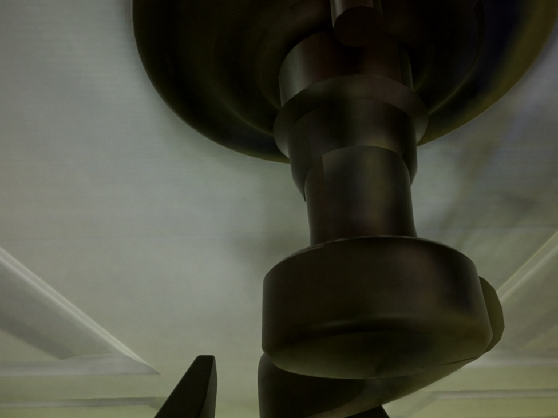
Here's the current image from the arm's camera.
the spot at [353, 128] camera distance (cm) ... 6.2
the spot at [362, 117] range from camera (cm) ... 6.3
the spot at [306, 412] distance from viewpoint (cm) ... 8.8
